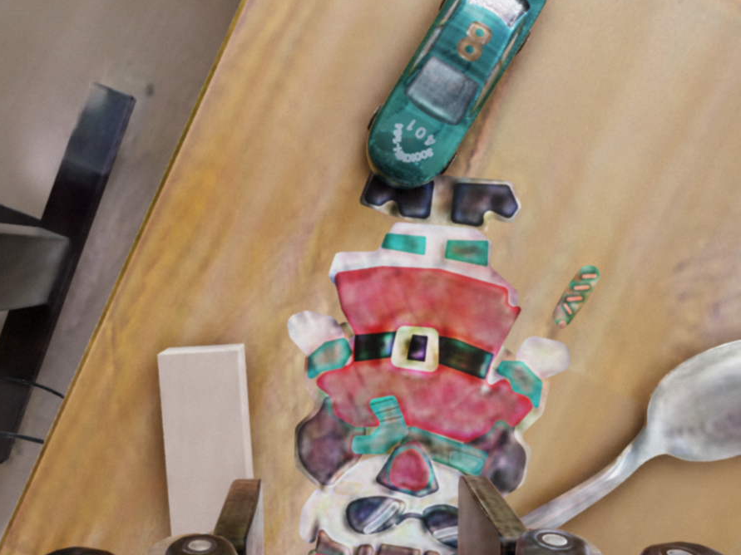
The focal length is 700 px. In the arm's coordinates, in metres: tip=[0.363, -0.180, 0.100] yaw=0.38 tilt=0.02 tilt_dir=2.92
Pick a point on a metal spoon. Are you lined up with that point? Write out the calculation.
Metal spoon: pixel (693, 410)
Where the gripper would land: (351, 446)
Error right in the picture ≈ 0.108 m
Error up in the picture ≈ 0.012 m
Picture right, in the arm's axes = (cos(yaw), sin(yaw)) = (cos(0.38), sin(0.38)) = (0.929, 0.371)
Picture up, in the arm's axes = (-sin(yaw), cos(yaw)) = (-0.371, 0.929)
Move = error right · picture right + error up · picture up = 0.108 · (0.929, 0.371) + 0.012 · (-0.371, 0.929) = (0.096, 0.051) m
New position = tip + move = (0.363, -0.180) + (0.096, 0.051) = (0.459, -0.129) m
Length of the move = √(0.096² + 0.051²) = 0.109 m
Lined up (within 0.02 m)? 0.109 ≥ 0.02, so no
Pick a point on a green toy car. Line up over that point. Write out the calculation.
Green toy car: pixel (479, 29)
Where the gripper would land: (351, 446)
Error right in the picture ≈ 0.034 m
Error up in the picture ≈ 0.124 m
Picture right, in the arm's axes = (cos(yaw), sin(yaw)) = (cos(0.38), sin(0.38)) = (0.929, 0.371)
Picture up, in the arm's axes = (-sin(yaw), cos(yaw)) = (-0.371, 0.929)
Move = error right · picture right + error up · picture up = 0.034 · (0.929, 0.371) + 0.124 · (-0.371, 0.929) = (-0.014, 0.128) m
New position = tip + move = (0.363, -0.180) + (-0.014, 0.128) = (0.349, -0.052) m
Length of the move = √((-0.014)² + 0.128²) = 0.129 m
Lined up to begin with (within 0.02 m)? 0.129 ≥ 0.02, so no
